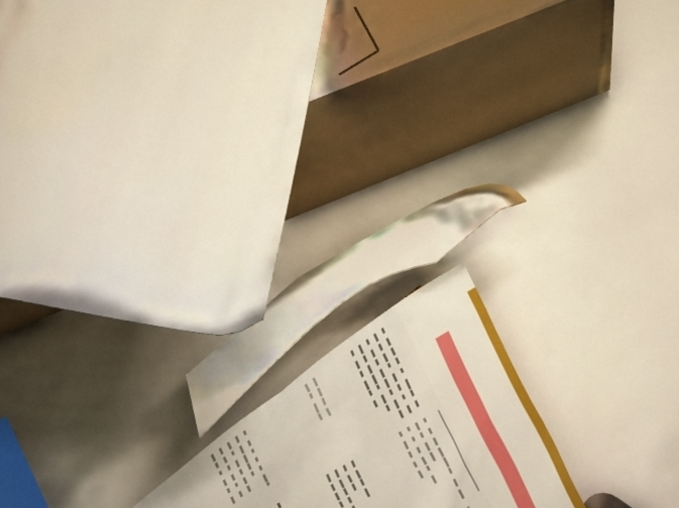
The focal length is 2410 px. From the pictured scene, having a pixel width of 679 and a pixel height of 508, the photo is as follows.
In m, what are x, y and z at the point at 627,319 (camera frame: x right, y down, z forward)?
(0.125, 0.028, 1.048)

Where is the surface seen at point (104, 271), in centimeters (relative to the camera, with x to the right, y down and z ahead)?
(-9.4, 0.7, 96.1)

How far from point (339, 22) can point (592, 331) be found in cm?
17.3

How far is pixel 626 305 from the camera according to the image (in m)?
1.052

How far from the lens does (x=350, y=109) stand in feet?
3.408

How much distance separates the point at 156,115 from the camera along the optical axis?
100.2 cm

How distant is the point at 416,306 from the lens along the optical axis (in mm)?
1024

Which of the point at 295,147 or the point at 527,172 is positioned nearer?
the point at 295,147

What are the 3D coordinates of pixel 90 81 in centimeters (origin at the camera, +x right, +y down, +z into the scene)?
(-10.5, -7.3, 101.2)

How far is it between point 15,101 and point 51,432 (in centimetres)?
14.4

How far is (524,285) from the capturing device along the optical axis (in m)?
1.061

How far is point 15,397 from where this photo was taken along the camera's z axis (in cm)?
104.7

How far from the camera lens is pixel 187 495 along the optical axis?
988 millimetres

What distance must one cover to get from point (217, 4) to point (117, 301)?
15.3cm

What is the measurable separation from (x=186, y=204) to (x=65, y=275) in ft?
0.194

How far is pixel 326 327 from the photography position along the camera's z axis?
41.58 inches

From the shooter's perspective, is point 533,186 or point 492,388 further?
point 533,186

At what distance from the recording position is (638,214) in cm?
107.7

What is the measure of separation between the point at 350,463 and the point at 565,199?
179 millimetres

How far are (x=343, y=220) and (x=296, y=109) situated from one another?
0.085 m

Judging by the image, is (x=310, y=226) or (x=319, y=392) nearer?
(x=319, y=392)
